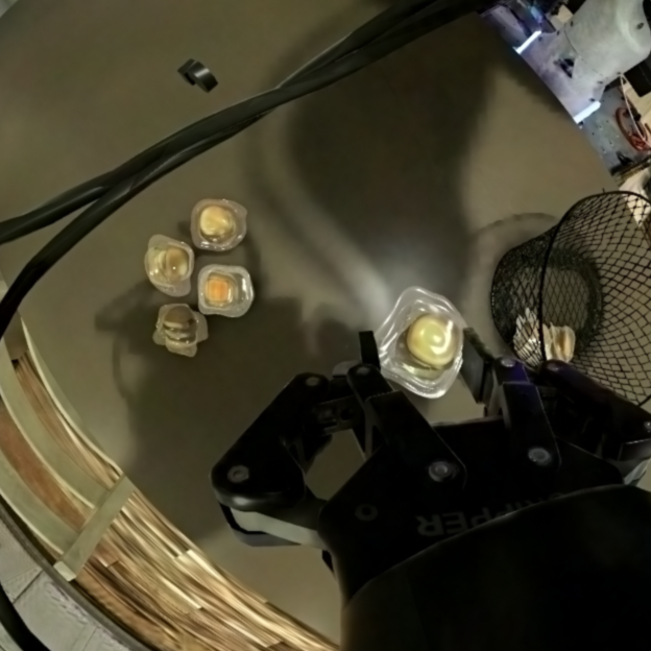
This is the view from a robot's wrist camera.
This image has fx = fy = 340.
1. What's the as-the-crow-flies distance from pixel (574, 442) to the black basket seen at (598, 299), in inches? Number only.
11.4
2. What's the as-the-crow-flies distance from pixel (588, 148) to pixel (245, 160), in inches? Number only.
15.3
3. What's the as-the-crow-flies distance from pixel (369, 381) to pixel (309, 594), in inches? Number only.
13.6
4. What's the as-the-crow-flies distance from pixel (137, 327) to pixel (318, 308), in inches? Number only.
6.6
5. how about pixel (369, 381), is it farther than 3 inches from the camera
Yes
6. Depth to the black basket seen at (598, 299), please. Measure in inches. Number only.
11.5
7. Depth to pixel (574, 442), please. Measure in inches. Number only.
4.0
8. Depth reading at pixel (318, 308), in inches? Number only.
11.3
